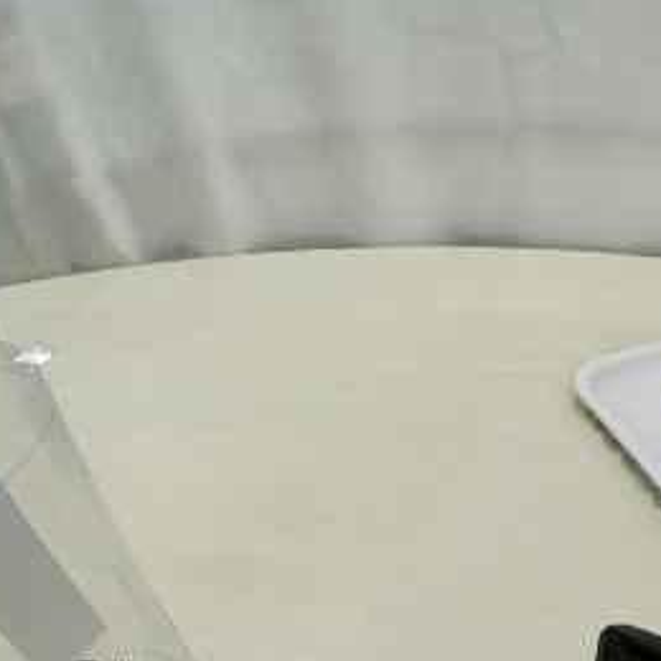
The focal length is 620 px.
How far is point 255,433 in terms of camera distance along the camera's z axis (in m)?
0.370

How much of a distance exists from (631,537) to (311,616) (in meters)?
0.157

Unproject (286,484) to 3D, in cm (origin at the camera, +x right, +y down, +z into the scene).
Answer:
(-2.4, 8.3, 32.8)

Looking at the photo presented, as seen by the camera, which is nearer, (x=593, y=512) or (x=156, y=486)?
(x=593, y=512)

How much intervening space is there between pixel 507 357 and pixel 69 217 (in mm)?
501

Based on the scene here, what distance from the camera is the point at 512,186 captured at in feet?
1.704

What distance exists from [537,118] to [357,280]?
20.6 centimetres

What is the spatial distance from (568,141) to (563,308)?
0.497 feet

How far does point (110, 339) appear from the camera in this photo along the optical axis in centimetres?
51.7

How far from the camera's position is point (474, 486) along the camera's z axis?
30.4 cm

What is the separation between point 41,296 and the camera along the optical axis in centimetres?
65.1

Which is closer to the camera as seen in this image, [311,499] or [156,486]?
[311,499]

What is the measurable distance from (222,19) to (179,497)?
40.3 centimetres

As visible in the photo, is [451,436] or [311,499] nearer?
[311,499]

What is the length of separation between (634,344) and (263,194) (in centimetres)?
35.4

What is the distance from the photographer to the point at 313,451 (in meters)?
0.347

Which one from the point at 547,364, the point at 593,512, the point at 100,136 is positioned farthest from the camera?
the point at 100,136

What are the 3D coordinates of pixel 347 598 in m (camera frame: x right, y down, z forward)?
(0.008, 0.118, 0.258)

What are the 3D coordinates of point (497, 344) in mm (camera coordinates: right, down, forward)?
(111, 6, 411)

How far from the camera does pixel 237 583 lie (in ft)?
0.899

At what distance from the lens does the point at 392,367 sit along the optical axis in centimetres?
40.6

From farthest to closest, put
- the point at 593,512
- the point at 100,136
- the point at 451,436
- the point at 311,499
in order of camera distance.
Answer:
1. the point at 100,136
2. the point at 451,436
3. the point at 311,499
4. the point at 593,512

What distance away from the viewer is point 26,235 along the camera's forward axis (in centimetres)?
68.3
